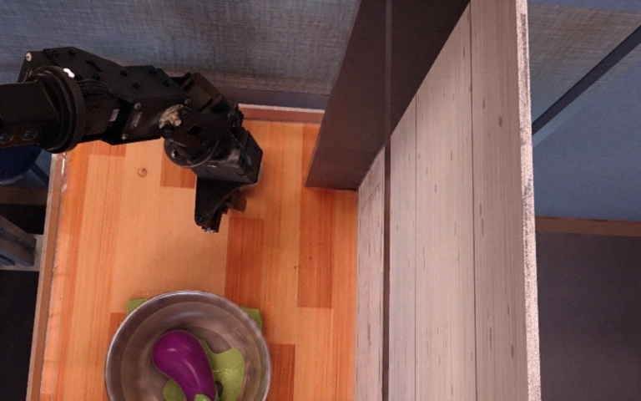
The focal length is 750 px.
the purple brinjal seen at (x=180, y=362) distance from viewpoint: 57.5 cm
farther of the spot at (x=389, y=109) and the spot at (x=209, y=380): the spot at (x=209, y=380)
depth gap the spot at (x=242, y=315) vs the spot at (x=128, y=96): 13.9 cm
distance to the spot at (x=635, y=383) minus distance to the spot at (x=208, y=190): 60.3 cm
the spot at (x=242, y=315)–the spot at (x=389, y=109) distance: 35.2 cm
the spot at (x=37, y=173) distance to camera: 102.5 cm
